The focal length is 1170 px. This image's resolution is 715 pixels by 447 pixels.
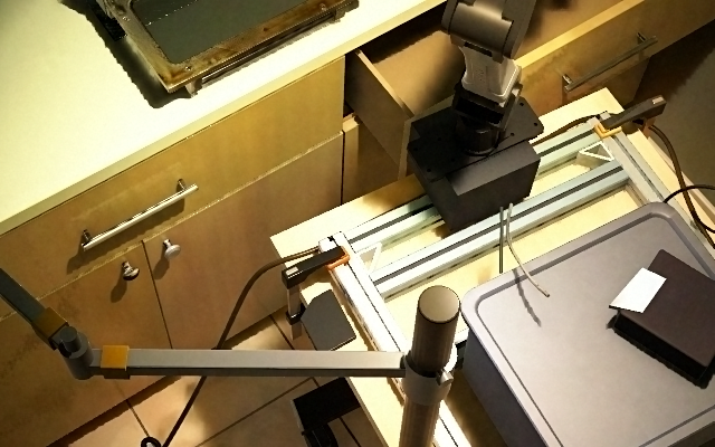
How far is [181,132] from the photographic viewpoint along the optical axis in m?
1.729

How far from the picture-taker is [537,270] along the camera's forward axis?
61.60 inches

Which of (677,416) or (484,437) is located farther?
(484,437)

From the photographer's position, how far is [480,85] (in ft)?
5.070

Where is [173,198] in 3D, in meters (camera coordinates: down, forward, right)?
(-0.039, 1.811, -0.284)

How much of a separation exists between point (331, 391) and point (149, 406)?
1.313 ft

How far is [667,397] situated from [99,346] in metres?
1.064

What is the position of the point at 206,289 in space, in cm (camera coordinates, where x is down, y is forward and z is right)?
(12.4, 219.0, -28.3)

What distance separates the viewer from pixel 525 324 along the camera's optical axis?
5.012ft

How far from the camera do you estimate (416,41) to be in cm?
208.6

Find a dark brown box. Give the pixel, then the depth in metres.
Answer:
[658, 297], 1.494 metres

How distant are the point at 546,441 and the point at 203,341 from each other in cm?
107.4

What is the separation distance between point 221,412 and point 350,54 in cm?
92.6

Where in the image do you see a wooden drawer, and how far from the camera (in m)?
(223, 149), 1.839 m

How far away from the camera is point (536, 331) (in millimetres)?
1523

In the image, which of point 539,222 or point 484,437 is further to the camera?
point 539,222

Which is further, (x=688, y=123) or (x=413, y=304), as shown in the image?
(x=688, y=123)

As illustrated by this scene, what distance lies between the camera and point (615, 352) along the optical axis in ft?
4.952

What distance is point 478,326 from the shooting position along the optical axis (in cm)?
151.8
